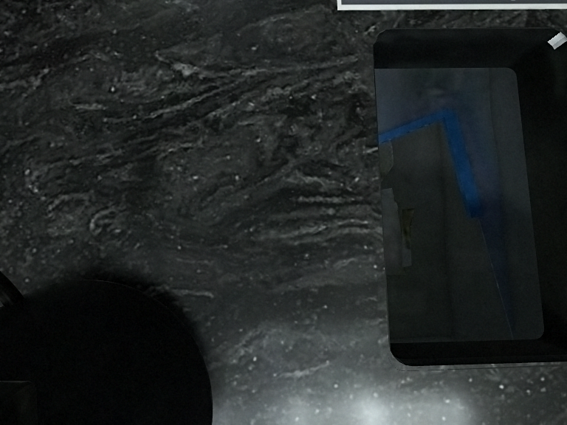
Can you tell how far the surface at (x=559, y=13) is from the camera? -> 228 millimetres
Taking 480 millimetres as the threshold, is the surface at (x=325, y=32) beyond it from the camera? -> no
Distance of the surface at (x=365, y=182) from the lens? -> 211 millimetres
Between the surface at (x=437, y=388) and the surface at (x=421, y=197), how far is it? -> 477 millimetres
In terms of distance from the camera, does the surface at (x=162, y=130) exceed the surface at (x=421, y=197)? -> no
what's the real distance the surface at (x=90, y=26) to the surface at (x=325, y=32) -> 166 millimetres
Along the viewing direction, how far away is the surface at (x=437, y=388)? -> 198 millimetres
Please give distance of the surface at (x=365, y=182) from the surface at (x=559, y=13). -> 193 millimetres
